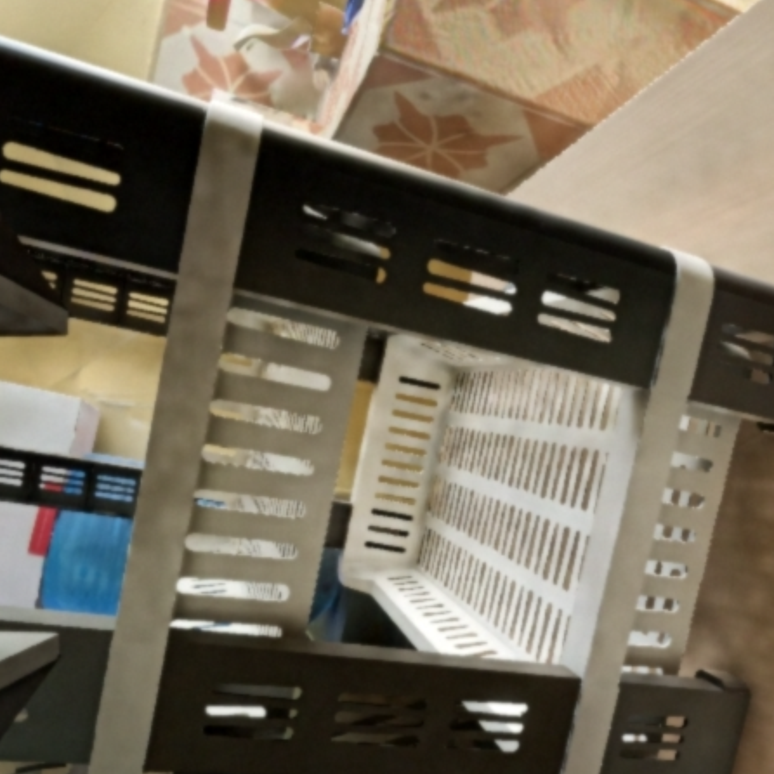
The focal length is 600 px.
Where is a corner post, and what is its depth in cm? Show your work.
Pixel: (396, 195)
Endpoints: (434, 341), (473, 186)
Apparent span = √((473 − 434)² + (341 − 186)²) = 160 px
Real span ≈ 6.4 cm
Depth = focal length × real span ÷ apparent span = 600 × 6.4 ÷ 160 = 24.0 cm
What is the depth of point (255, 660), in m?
0.23
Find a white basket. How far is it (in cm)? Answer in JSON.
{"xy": [259, 528], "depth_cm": 25.1}
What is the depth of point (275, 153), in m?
0.21
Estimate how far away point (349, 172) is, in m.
0.22
